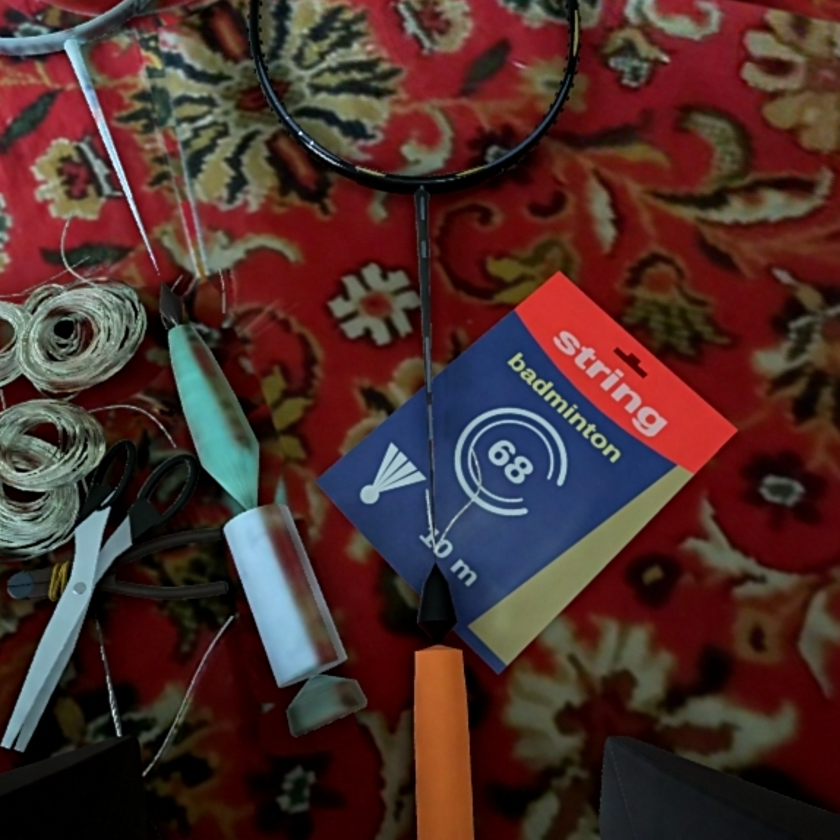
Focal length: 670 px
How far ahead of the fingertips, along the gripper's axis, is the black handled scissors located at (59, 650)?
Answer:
20.1 centimeters.
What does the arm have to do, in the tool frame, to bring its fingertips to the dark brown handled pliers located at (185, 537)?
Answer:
Left 9.9 centimeters / down 3.1 centimeters / forward 23.3 centimeters.
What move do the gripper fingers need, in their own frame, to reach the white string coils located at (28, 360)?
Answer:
Left 17.7 centimeters / up 5.1 centimeters / forward 25.8 centimeters.
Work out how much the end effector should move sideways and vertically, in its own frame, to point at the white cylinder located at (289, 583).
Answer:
Left 4.4 centimeters / down 4.2 centimeters.
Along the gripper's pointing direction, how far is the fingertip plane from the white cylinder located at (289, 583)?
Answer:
19.9 centimeters.
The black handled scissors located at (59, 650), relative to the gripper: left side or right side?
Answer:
Left.
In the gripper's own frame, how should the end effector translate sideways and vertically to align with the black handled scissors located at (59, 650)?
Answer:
Left 14.8 centimeters / down 7.4 centimeters.
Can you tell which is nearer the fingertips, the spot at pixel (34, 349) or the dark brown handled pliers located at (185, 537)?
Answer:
The dark brown handled pliers located at (185, 537).
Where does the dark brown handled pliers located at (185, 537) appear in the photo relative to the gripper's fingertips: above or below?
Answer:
Above.
